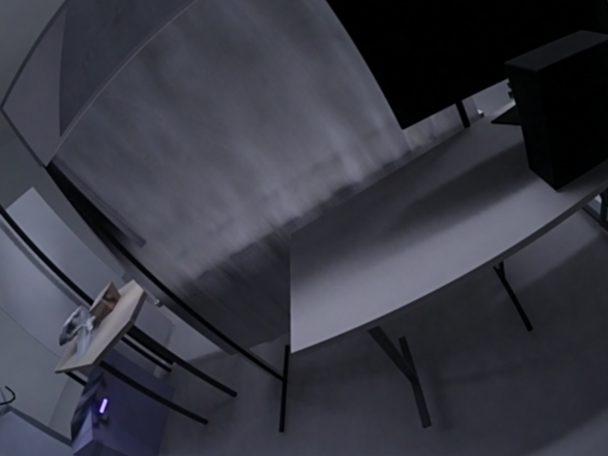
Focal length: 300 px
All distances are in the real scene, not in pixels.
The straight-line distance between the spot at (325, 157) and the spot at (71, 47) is 81.0 centimeters.
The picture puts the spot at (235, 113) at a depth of 73.0 centimeters.
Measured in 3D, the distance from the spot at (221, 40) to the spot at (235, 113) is 20.0 centimeters.
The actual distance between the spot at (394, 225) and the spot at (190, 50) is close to 65.9 centimeters.
